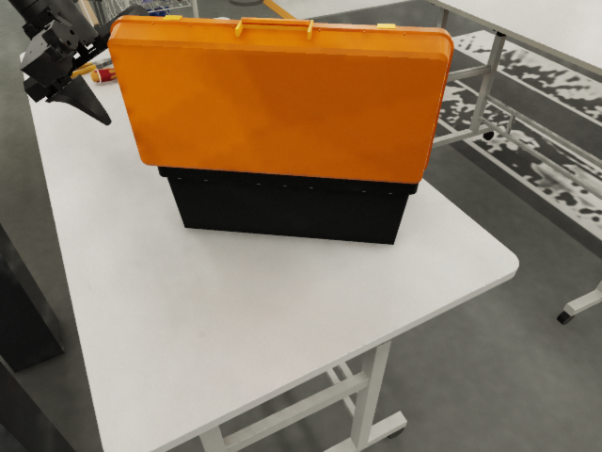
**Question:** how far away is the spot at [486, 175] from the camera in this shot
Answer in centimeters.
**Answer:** 207.6

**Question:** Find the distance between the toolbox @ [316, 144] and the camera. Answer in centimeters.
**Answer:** 52.5

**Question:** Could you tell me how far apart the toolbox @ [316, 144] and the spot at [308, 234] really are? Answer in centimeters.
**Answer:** 20.8

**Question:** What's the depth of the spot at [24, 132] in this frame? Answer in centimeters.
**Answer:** 235.9

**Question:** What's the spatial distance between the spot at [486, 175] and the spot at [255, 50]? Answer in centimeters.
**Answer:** 184.5

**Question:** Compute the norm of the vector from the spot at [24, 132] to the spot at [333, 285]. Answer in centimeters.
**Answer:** 232.3

